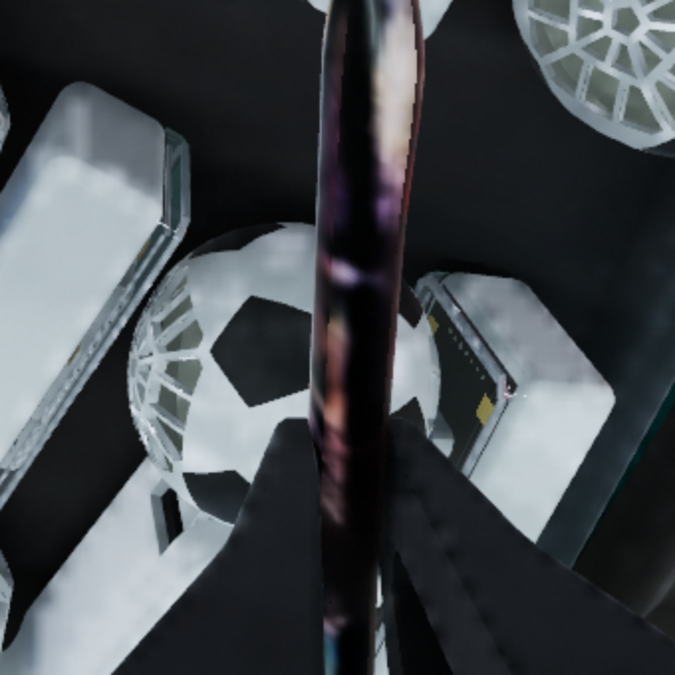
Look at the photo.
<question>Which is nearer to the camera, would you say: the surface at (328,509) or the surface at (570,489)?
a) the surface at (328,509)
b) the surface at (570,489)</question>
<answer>a</answer>
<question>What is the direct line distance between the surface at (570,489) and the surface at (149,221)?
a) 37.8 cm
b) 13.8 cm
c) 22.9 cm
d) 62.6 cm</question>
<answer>b</answer>
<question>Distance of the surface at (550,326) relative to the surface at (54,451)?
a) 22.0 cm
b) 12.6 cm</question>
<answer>b</answer>
